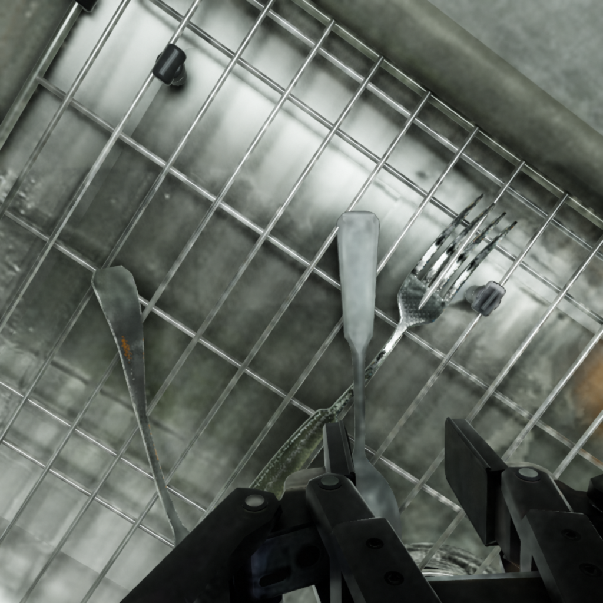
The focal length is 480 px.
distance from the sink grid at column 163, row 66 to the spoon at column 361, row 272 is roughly 12.7cm
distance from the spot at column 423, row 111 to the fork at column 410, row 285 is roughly 8.4cm
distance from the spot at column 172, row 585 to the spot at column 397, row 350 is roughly 19.1cm
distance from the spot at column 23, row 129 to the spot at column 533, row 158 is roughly 24.5cm
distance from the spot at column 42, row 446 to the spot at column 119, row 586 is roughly 9.4cm
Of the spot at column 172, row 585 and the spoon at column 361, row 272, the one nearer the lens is the spot at column 172, row 585.
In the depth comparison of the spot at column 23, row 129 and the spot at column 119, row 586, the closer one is the spot at column 23, row 129.
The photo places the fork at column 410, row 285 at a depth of 23.0cm.
